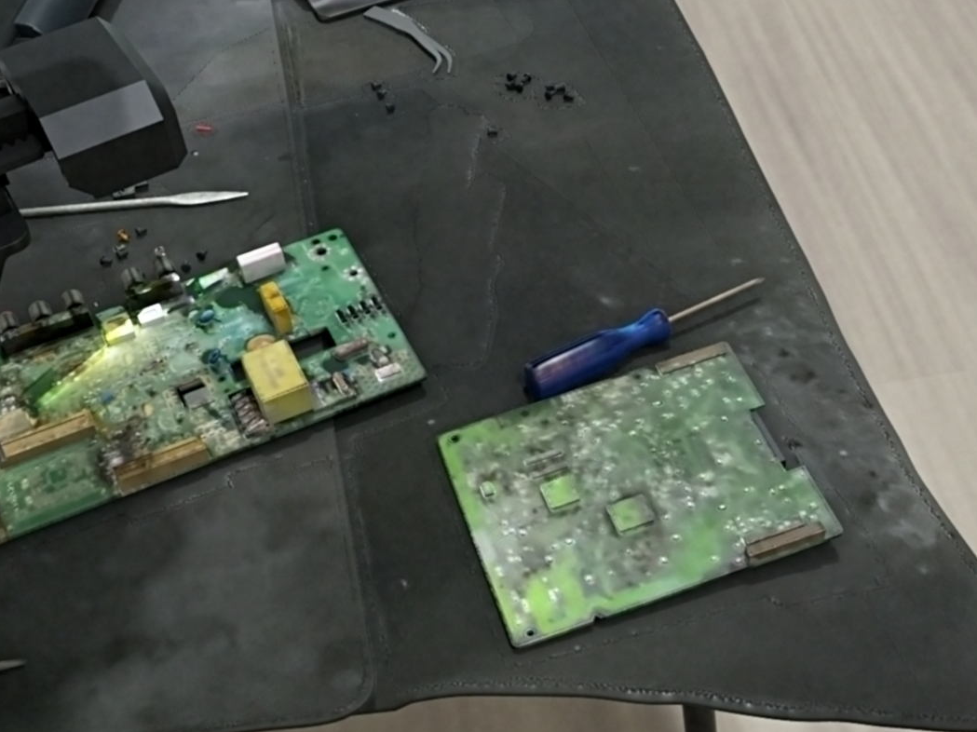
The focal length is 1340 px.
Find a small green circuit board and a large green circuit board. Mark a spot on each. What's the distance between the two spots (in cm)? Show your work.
Small green circuit board: at (595, 503), depth ~ 48.1 cm
Large green circuit board: at (73, 367), depth ~ 54.4 cm
Offset across the image ~ 21.4 cm
Depth offset = 54.4 - 48.1 = 6.3 cm
Total distance = sqrt(offset across the image**2 + depth offset**2) = sqrt(21.4**2 + 6.3**2) = 22.3 cm
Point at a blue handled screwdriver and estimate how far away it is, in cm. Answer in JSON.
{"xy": [568, 369], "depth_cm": 51.4}
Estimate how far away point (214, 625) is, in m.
0.462
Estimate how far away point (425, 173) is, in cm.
62.1
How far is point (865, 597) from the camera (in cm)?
45.5
